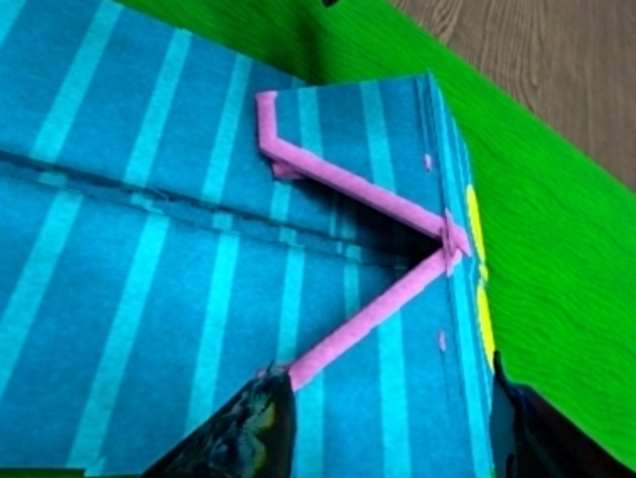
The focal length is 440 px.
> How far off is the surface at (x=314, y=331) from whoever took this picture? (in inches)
It's 6.6 inches away.
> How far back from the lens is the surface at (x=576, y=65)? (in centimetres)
Roughly 50.7 centimetres.
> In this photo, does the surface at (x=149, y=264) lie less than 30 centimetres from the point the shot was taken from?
yes
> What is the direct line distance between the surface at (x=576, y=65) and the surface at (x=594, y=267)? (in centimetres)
It's about 37.0 centimetres.
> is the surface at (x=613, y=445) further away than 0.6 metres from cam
no
